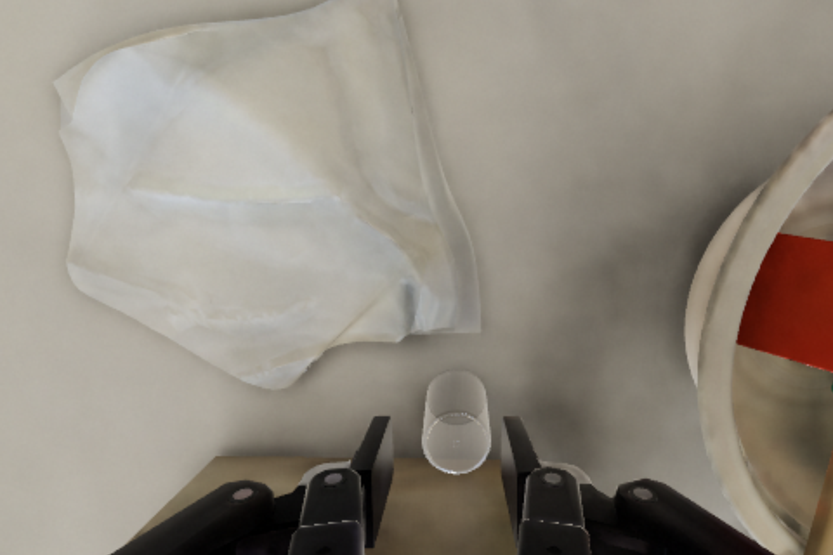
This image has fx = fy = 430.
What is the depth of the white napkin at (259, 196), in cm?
15.3
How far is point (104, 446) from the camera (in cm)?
17.3
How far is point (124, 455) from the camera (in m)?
0.17
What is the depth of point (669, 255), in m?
0.16
